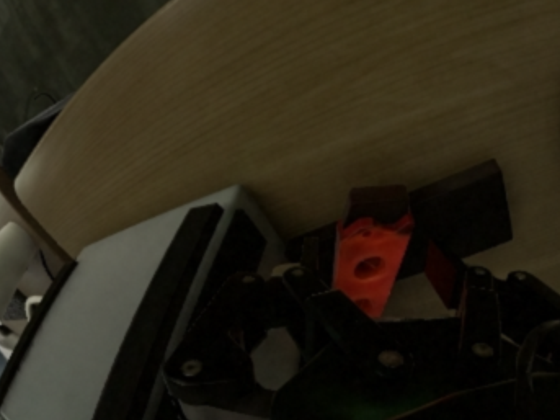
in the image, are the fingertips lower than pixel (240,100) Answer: Yes.
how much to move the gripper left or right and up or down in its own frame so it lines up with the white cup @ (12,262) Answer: Left by 15.5 inches, then down by 2.4 inches.
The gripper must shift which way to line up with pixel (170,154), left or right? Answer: Left.
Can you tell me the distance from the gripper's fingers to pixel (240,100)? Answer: 4.4 inches.
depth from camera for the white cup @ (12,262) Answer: 9.9 inches.
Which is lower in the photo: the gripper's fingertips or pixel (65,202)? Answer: The gripper's fingertips.
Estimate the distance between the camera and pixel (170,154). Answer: 7.7 inches.
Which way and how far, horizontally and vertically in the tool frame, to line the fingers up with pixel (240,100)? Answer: Left by 2.9 inches, then up by 3.2 inches.
